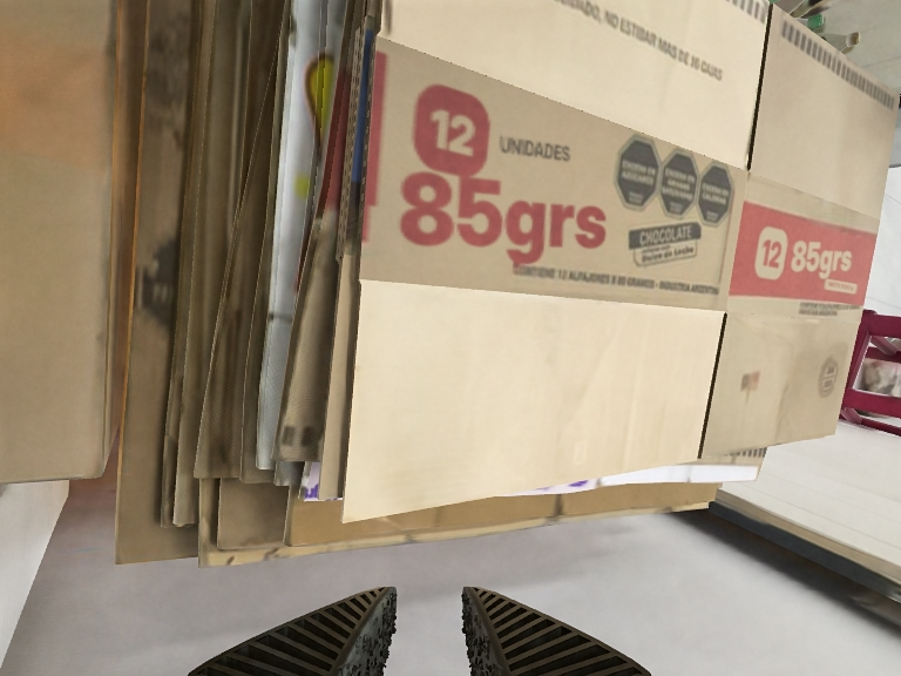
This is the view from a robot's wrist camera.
- How far away does the cardboard box at pixel <617, 169> sit from the point where this was shot? In cm, please. Leave out the unit.
= 23.3
- Estimate the camera's range to the flat cardboard box at pixel <269, 404>. In cm, please. Leave out the unit.
= 24.0
- sideways and vertical correction to aim the gripper at the cardboard box at pixel <617, 169>? In cm, please.
= right: 8.7; up: 15.3
- Could you tell me how far to the left or right the point at <629, 452> is from the fingers? In cm, please.
= right: 10.8
